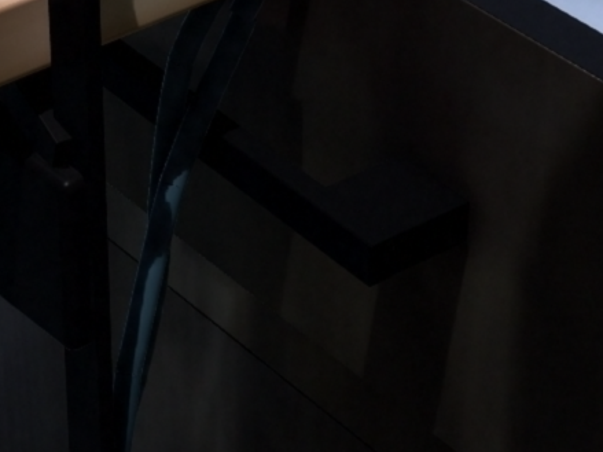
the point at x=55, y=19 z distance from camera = 645 millimetres
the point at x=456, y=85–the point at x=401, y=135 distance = 37 millimetres
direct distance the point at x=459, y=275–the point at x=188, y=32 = 112 millimetres
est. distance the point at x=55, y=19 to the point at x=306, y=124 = 139 millimetres
